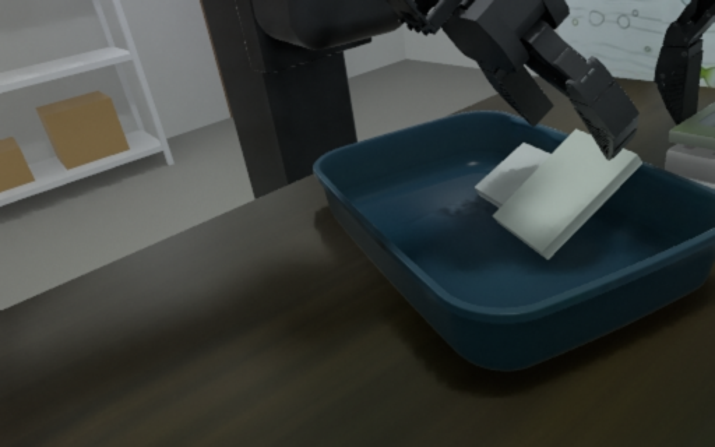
> Please report the distance between the lens and the spot at pixel (x=703, y=81).
A: 81.6 centimeters
B: 687.5 centimeters
C: 337.8 centimeters
D: 166.0 centimeters
A
> The spot at pixel (x=485, y=190) or the spot at pixel (x=464, y=152), farther from camera?
A: the spot at pixel (x=485, y=190)
B: the spot at pixel (x=464, y=152)
B
> Find the depth of the spot at pixel (x=687, y=254).
A: 174.9 centimeters
B: 79.5 centimeters
C: 36.2 centimeters
C
> Estimate how far from the lens the spot at pixel (x=517, y=122) is.
A: 61.4 centimeters
B: 29.6 centimeters
A
> depth of the spot at pixel (x=521, y=220)
A: 50.7 centimeters
B: 16.7 centimeters
C: 29.1 centimeters
A
> please estimate depth for the spot at pixel (x=507, y=88)
A: 11.8 centimeters
B: 24.0 centimeters
C: 100.5 centimeters
D: 49.1 centimeters
D
> Distance, the spot at pixel (x=507, y=88) to the spot at pixel (x=687, y=254)?
A: 73.6 centimeters
B: 48.5 centimeters
C: 21.0 centimeters
D: 31.9 centimeters
C
